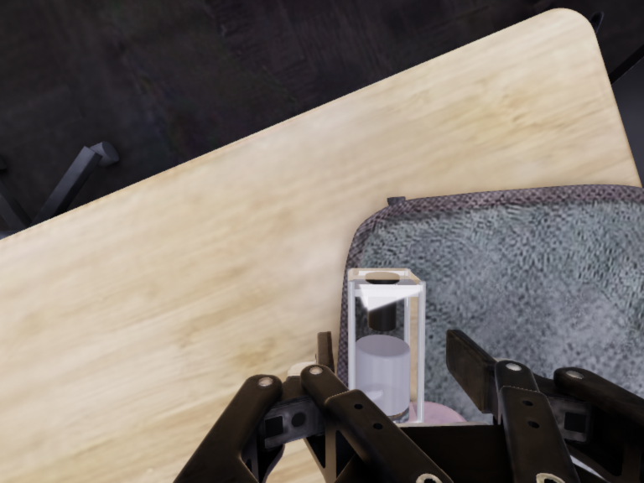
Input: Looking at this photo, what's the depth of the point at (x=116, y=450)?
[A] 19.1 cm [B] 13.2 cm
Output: [A] 19.1 cm
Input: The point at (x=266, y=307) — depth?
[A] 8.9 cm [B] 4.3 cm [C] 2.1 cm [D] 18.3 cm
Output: [D] 18.3 cm
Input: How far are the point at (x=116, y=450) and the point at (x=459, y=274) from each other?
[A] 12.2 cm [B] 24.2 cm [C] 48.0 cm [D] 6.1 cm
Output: [B] 24.2 cm
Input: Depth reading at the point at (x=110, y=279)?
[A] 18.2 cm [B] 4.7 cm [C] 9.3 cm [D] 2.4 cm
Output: [A] 18.2 cm
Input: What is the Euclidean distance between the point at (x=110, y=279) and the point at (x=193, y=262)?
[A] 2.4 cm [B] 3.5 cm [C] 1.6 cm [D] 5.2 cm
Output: [D] 5.2 cm
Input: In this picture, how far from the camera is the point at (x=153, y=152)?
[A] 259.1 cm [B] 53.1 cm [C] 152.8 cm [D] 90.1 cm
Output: [D] 90.1 cm
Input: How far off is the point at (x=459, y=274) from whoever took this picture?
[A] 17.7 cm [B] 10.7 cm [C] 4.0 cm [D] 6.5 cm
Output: [A] 17.7 cm
